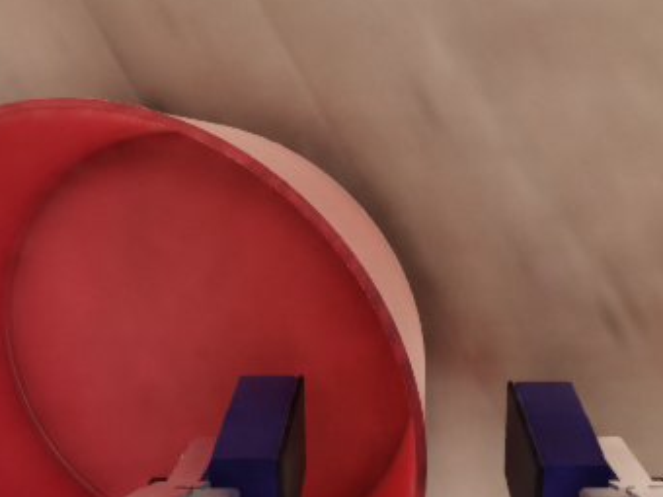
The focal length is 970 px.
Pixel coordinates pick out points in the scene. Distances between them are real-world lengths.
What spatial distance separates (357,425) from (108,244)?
0.218ft

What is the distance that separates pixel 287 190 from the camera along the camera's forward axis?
0.495 feet

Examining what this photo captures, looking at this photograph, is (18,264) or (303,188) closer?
(303,188)

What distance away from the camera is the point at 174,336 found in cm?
21.4

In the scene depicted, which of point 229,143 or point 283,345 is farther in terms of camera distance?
point 283,345

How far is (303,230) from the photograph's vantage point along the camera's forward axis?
19.9 centimetres

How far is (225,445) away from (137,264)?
0.259 feet

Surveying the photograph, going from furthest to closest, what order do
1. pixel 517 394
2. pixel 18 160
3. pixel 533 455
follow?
1. pixel 18 160
2. pixel 517 394
3. pixel 533 455

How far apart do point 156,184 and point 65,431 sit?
0.065 m

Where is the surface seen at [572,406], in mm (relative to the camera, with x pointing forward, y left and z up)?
(156, -39, -26)

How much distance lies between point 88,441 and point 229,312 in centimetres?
5.0

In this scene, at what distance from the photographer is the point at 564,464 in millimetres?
137

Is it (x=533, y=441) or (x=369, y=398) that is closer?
(x=533, y=441)

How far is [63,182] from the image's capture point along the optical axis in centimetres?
21.2

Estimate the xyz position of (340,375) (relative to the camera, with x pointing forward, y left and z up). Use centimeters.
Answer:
(20.5, -0.2, -2.7)

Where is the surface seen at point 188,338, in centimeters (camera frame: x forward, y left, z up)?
(21.3, 3.1, -2.0)

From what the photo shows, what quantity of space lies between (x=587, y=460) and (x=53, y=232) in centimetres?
13.0

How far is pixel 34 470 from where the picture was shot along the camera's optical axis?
224 millimetres

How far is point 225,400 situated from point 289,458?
0.070 meters

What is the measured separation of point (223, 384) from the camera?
0.213 meters

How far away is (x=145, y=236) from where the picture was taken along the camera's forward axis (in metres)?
0.210

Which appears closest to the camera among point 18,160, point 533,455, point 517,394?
point 533,455

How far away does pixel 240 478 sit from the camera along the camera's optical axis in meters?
0.139
